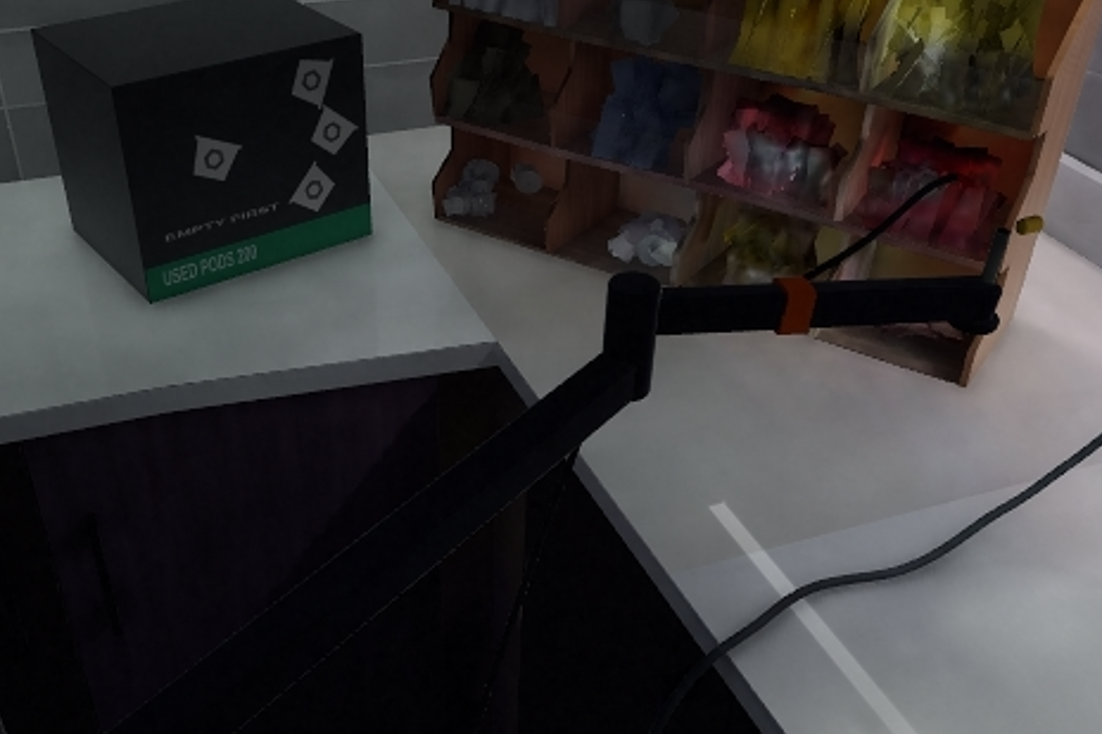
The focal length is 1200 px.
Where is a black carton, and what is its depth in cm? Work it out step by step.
Location: (245, 150)
Edge pixels: (62, 171), (365, 111)
Apparent size = sqrt((365 - 62)^2 + (171 - 111)^2) = 309 px
Real size: about 37.0 cm
Depth = focal length * real size / apparent size = 1200 * 37.0 / 309 = 143.7 cm
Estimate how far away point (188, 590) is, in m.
1.413
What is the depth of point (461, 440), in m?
1.430
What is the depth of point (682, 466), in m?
1.139
